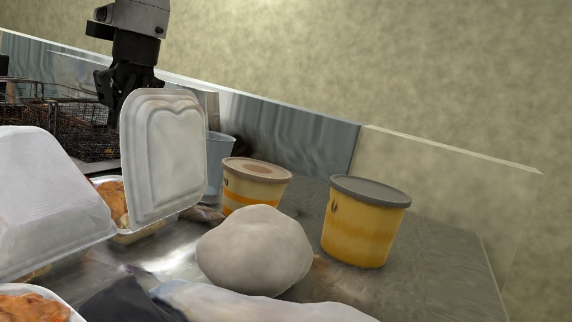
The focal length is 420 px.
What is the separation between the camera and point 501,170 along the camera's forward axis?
1.12 metres

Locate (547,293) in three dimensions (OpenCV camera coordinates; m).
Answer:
(1.167, 0.589, 1.863)

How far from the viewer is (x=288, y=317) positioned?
0.45 metres

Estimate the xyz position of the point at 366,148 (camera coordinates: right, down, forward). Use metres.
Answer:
(0.245, -0.036, 1.267)

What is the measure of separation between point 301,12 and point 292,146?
1145mm

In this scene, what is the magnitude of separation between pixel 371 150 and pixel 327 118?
167 millimetres

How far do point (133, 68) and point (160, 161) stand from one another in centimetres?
22.3

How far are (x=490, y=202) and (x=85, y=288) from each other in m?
1.03

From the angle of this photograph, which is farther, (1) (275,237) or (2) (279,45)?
(2) (279,45)

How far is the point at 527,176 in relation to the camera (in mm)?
1101

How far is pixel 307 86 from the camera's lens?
223.5 centimetres

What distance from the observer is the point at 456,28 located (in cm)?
191.8

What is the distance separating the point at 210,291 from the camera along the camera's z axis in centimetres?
48.2

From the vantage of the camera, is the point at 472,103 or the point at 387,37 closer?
the point at 472,103

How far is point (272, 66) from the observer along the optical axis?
230.8 centimetres

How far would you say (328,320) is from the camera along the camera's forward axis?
0.47 meters
